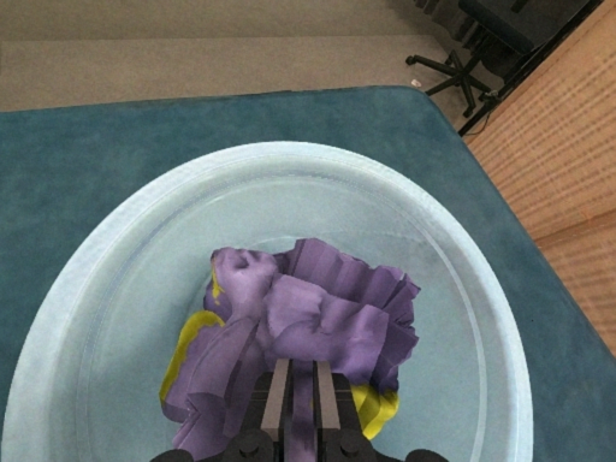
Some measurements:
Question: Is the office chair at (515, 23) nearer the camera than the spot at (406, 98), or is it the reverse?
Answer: spot at (406, 98)

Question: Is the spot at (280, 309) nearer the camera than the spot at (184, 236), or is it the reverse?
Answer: spot at (280, 309)

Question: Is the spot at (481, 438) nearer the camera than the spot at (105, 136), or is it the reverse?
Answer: spot at (481, 438)

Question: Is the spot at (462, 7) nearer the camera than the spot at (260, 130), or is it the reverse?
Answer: spot at (260, 130)

